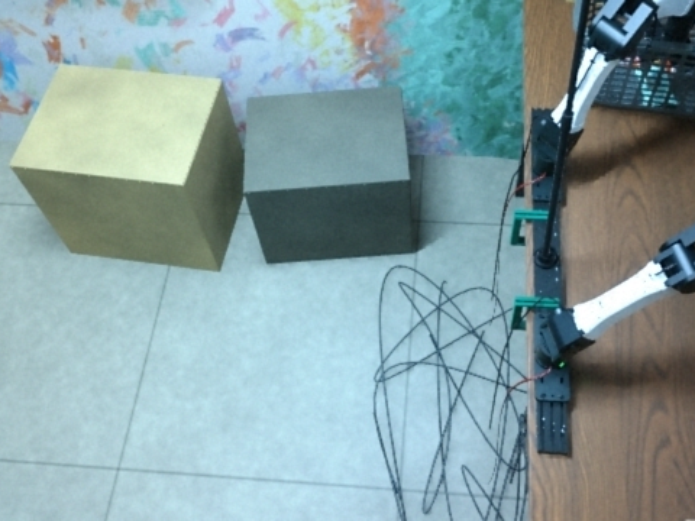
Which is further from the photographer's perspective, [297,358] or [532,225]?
[297,358]

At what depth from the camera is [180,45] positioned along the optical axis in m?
2.62

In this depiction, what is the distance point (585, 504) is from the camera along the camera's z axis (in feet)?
5.11

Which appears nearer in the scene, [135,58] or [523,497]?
[523,497]

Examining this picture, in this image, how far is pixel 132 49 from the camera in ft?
8.75

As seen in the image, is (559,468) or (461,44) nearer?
(559,468)

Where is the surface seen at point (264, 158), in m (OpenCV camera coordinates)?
(-0.254, -0.312, 2.476)

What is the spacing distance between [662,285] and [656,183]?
553 mm

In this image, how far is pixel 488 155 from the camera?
2.93m

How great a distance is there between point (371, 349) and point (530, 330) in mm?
892

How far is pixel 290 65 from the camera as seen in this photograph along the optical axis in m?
2.65

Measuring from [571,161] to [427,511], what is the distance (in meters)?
1.05

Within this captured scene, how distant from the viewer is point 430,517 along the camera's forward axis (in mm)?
2291

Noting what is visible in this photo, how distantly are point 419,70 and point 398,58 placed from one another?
0.265 feet

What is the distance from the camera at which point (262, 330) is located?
2.64m

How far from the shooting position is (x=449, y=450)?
238.6 cm

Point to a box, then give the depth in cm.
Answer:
[326, 175], 242.3 cm

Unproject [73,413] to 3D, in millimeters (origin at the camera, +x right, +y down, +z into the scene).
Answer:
(-856, 477, 2548)
